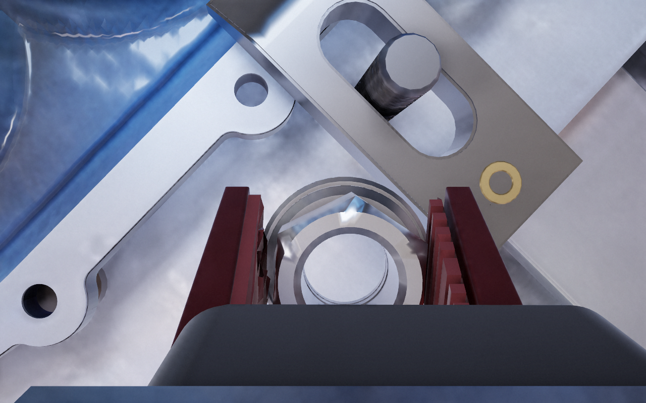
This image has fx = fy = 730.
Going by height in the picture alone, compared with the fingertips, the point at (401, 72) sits higher.
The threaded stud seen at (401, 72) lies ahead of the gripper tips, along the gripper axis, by 0.05 meters.
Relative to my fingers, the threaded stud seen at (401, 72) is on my right.
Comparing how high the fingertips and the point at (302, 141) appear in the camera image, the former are lower.
